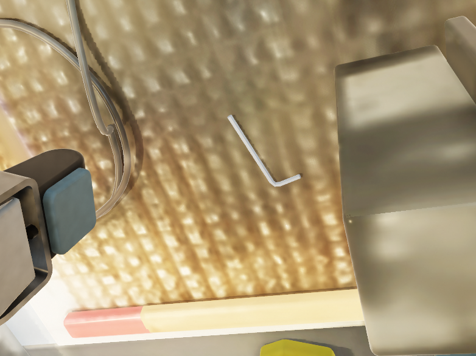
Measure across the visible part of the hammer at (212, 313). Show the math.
Real size: about 2.3 cm
Opposite edges: (212, 300), (214, 329)
Size in the image = sqrt((214 - 212)^2 + (329 - 300)^2) = 29 px
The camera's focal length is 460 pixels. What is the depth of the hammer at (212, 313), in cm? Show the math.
Depth = focal length * real size / size in the image = 460 * 2.3 / 29 = 36.5 cm
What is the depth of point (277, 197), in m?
0.30
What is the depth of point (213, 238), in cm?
33.3
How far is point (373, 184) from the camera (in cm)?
13.1
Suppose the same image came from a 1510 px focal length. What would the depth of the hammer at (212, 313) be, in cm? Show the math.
Depth = focal length * real size / size in the image = 1510 * 2.3 / 29 = 119.8 cm
